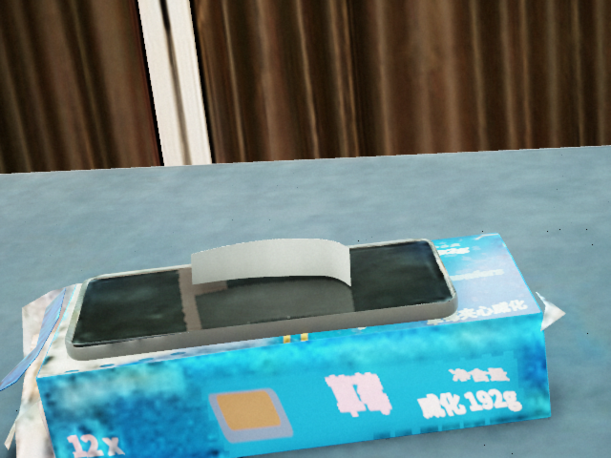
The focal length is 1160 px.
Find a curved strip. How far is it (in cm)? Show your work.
Pixel: (245, 258)
Opposite edges: (191, 260), (349, 262)
Size in pixels = √((349 - 191)² + (262 - 260)²) = 158 px
Actual size ≈ 7.0 cm
Distance = focal length · actual size / size in pixels = 1160 · 7.0 / 158 = 51.4 cm
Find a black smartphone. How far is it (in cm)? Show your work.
Pixel: (166, 322)
Opposite edges: (70, 320), (448, 275)
Size in pixels = √((448 - 70)² + (320 - 275)²) = 381 px
Actual size ≈ 16.6 cm
Distance = focal length · actual size / size in pixels = 1160 · 16.6 / 381 = 50.5 cm
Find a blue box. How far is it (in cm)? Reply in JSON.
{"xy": [326, 393], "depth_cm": 48.4}
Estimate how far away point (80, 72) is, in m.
1.342
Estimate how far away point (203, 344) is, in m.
0.484
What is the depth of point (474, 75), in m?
1.310
